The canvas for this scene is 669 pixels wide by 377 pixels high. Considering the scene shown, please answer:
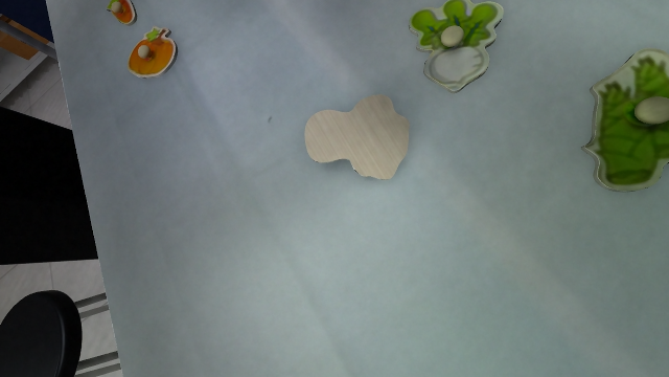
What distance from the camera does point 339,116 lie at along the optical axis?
5.94 inches

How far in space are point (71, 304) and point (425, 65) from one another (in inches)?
39.59

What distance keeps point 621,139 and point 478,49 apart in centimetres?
8.9

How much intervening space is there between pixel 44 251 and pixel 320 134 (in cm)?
48.0

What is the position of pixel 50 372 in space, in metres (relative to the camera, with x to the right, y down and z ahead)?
(-0.697, 0.451, 0.570)

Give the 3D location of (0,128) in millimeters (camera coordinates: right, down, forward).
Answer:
(-409, -74, 284)

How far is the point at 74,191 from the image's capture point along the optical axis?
0.310 metres

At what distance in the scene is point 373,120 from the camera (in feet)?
0.490

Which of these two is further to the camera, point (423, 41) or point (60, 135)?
point (60, 135)

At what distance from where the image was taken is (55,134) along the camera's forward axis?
0.338 meters

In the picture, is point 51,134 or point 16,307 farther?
point 16,307

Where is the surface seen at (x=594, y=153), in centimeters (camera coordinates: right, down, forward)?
(13.4, -1.8, 12.0)

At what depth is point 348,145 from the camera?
0.490ft

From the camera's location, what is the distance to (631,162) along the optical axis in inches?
4.51

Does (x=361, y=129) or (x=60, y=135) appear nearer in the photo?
(x=361, y=129)

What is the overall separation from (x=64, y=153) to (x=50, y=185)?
0.069m

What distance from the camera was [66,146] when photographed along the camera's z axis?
13.38 inches

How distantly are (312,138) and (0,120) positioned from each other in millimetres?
428

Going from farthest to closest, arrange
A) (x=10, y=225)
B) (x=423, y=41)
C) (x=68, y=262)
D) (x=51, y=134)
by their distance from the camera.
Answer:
(x=68, y=262) > (x=51, y=134) > (x=10, y=225) > (x=423, y=41)

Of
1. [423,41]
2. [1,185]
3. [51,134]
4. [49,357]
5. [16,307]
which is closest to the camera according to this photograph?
[423,41]

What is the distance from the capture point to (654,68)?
0.120 meters

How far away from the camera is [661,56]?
12.0cm

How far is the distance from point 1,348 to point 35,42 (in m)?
0.816
